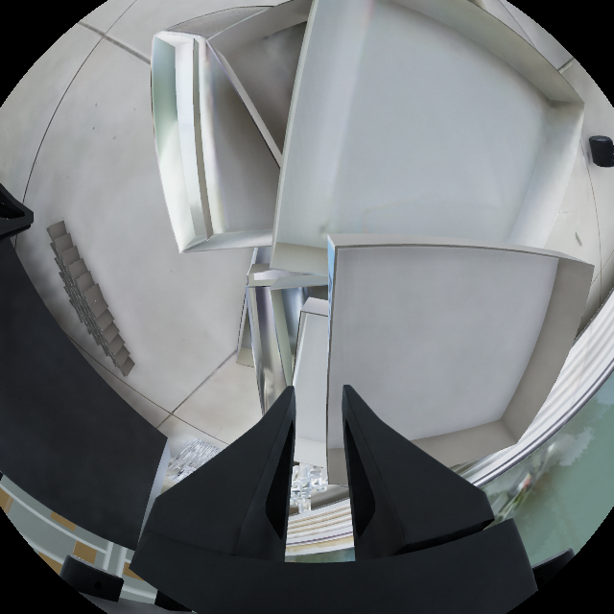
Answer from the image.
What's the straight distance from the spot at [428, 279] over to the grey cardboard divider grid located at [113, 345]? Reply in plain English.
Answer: They're about 36.0 cm apart.
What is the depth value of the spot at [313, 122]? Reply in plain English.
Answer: 9.0 cm.
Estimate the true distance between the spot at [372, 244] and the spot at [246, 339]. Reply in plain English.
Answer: Straight line: 24.3 cm.
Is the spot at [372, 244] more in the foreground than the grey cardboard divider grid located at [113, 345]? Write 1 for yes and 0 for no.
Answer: 1
